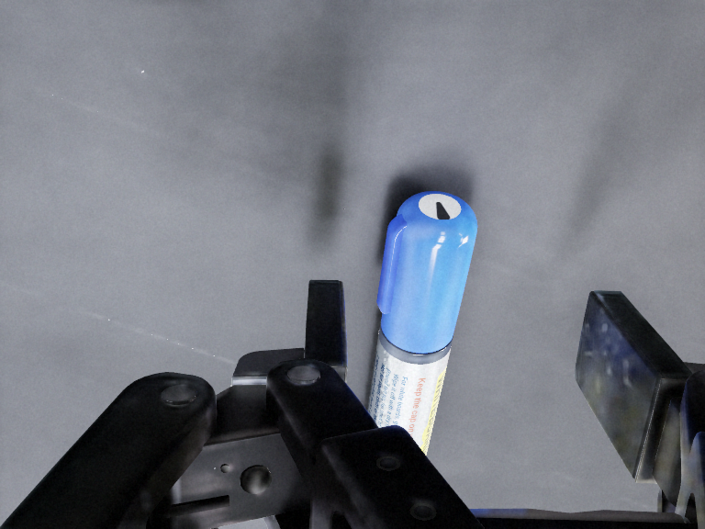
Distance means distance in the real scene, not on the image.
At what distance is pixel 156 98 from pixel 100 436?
0.079 meters

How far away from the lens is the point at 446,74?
0.526 ft

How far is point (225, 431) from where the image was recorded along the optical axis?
118mm

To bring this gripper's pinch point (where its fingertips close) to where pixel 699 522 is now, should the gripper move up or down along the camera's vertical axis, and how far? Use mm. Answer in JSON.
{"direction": "down", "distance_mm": 19}

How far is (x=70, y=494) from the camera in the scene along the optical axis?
9.5 cm

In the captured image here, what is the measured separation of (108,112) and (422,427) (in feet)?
0.356

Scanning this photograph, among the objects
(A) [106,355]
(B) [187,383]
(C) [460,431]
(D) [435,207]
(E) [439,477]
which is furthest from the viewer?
(C) [460,431]

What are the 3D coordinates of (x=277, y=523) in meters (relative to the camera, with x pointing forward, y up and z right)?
(0.123, -0.040, -0.011)

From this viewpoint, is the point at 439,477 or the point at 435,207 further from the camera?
the point at 435,207

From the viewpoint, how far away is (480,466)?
9.81 inches

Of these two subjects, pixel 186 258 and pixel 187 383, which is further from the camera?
pixel 186 258

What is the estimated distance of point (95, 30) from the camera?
0.152 metres

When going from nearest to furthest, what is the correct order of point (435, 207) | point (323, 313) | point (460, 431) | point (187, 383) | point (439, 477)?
point (439, 477)
point (187, 383)
point (323, 313)
point (435, 207)
point (460, 431)

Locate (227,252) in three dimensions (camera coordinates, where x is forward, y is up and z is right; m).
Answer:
(0.189, 0.003, -0.029)

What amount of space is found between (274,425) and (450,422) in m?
0.123

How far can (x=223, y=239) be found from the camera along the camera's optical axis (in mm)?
186

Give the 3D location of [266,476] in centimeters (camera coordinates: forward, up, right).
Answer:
(12.0, -3.1, -1.3)

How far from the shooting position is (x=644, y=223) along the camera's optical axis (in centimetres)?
18.8

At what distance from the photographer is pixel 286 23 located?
5.99 inches

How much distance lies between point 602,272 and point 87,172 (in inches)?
4.81

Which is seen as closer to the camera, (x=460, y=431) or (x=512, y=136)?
(x=512, y=136)

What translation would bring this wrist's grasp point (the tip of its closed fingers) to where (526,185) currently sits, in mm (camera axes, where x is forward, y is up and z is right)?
(6, 29, 16)

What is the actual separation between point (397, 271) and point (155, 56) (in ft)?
0.218

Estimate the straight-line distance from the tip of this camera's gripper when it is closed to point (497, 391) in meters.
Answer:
0.060

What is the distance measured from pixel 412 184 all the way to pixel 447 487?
0.312ft

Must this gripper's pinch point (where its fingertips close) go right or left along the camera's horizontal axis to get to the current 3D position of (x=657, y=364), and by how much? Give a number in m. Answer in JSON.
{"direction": "right", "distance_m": 0.029}

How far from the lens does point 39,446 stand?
0.770 ft
